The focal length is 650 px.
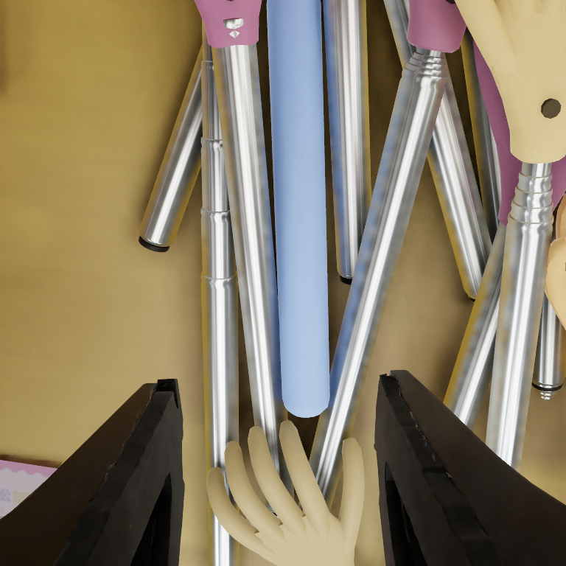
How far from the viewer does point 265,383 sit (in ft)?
0.58

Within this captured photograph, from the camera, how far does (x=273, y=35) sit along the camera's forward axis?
0.498ft

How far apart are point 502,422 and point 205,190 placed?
96 mm

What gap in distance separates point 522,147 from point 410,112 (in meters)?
0.02

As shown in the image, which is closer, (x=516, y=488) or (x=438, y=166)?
(x=516, y=488)

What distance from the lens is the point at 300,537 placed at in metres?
0.18

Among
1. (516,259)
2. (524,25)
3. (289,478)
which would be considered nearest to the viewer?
(524,25)

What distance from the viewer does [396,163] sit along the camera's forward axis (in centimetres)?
14.6

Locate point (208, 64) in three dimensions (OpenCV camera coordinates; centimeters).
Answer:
(-1.7, -5.0, 14.8)

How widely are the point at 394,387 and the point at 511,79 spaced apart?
7.3 cm

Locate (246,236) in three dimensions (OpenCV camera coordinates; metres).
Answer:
(-0.009, -0.011, 0.156)

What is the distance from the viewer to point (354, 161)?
0.16 meters

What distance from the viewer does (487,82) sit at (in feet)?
0.47

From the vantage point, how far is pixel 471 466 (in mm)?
68

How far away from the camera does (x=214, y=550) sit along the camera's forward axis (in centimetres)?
20.1

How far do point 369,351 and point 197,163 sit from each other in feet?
0.21

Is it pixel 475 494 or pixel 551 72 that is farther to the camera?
pixel 551 72
